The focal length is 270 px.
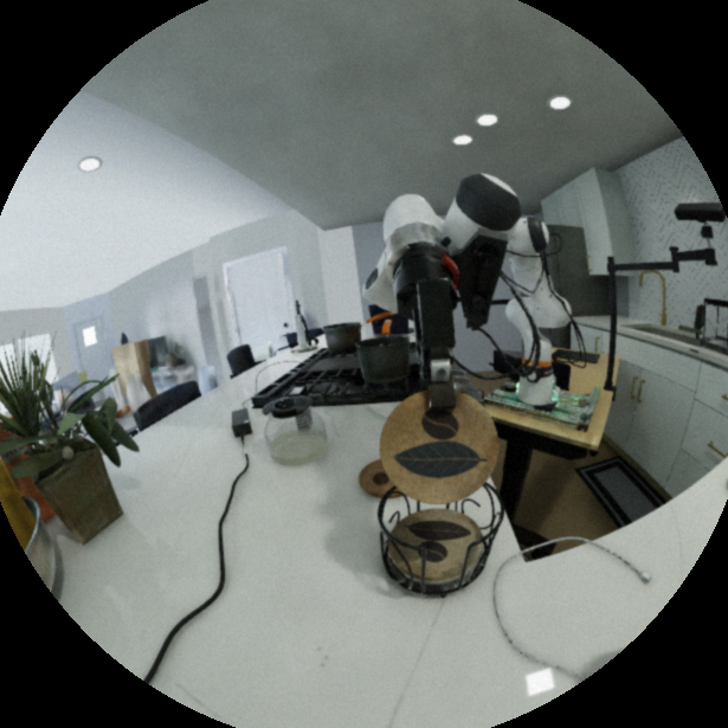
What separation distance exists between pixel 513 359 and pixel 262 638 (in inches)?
50.05

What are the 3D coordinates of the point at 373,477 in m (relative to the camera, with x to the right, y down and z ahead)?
(0.015, 0.176, 0.392)

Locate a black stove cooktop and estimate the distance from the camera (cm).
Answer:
(400, 392), 71.1 cm

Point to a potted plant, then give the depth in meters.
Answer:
(90, 482), 0.234 meters

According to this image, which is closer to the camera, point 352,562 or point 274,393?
point 352,562

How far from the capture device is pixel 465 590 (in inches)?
7.35

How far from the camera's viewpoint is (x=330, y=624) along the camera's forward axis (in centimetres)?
16.8

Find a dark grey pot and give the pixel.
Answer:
(374, 365)

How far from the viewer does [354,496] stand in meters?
0.364

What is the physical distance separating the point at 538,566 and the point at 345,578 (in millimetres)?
208

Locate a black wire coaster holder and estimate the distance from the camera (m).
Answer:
(457, 588), 0.184 m

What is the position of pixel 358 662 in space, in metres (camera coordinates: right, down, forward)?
(-0.005, 0.253, 0.126)

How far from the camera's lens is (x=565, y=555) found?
0.181 m

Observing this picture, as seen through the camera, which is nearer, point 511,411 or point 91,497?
point 91,497

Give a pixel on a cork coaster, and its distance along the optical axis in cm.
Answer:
(420, 461), 19.9 cm

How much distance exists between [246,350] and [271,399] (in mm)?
1299

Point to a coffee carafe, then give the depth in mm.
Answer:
[294, 420], 450 mm

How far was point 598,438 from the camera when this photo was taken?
0.620 meters

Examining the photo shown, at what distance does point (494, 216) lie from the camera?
0.283 metres

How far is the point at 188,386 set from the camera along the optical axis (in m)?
1.077

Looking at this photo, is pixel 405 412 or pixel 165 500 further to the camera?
pixel 165 500

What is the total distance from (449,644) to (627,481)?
1908mm

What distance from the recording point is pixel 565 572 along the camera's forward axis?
162 mm
